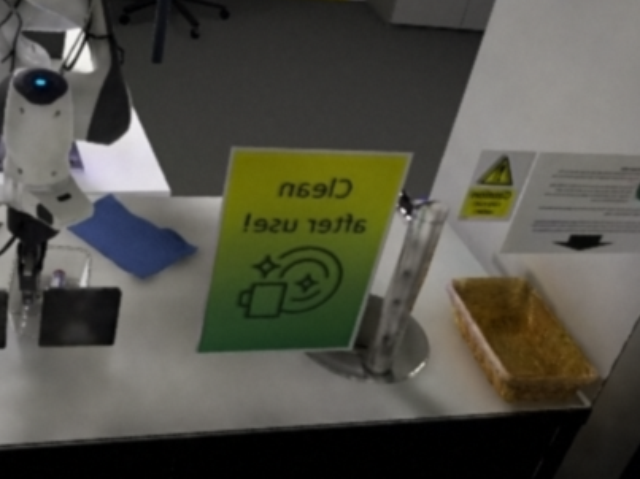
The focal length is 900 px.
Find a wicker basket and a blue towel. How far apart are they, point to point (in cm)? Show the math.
Wicker basket: pixel (491, 314), depth ≈ 149.3 cm
Blue towel: pixel (123, 248), depth ≈ 148.1 cm
Difference in the image plane ≈ 62.3 cm
Depth difference = 149.3 - 148.1 = 1.2 cm
Straight-line distance = √(difference in the image plane² + depth difference²) = √(62.3² + 1.2²) = 62.3 cm
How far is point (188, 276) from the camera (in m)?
1.46
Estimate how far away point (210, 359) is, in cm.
130.5
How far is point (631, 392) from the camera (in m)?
1.28
